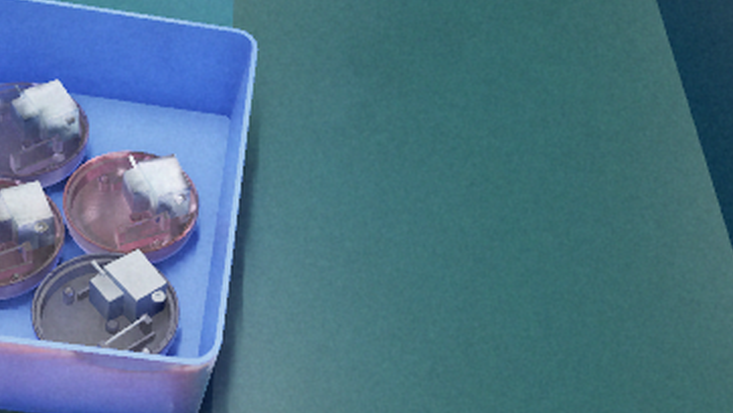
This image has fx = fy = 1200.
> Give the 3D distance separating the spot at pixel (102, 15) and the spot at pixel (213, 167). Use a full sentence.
distance from the spot at pixel (102, 15) to the spot at pixel (213, 167) is roughly 9 cm
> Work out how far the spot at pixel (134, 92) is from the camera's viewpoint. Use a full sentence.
The camera is separated from the spot at pixel (134, 92) by 63 cm.
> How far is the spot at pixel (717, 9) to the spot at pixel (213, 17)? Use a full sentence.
The distance from the spot at pixel (717, 9) to the spot at pixel (213, 17) is 34 cm.
